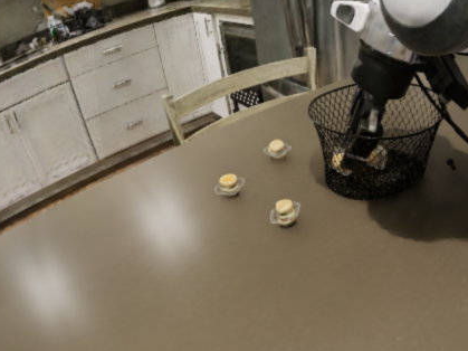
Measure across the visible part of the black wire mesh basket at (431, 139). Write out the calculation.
Actual size ≈ 15.6 cm
Opposite edges: (317, 133), (427, 158)
Size in pixels = √((427 - 317)² + (158 - 133)²) = 113 px
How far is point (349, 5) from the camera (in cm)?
41.7
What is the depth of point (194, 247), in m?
0.48
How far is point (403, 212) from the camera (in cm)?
49.0
